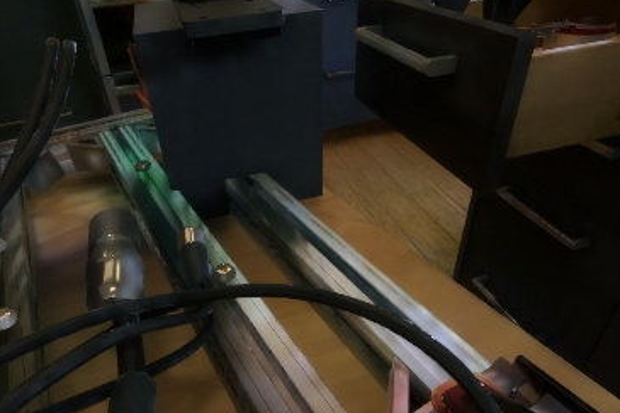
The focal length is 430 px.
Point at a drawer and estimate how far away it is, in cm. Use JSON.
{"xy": [578, 252], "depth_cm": 67.5}
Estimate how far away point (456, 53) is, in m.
0.426
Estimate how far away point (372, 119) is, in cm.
207.2
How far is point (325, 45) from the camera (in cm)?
180.5
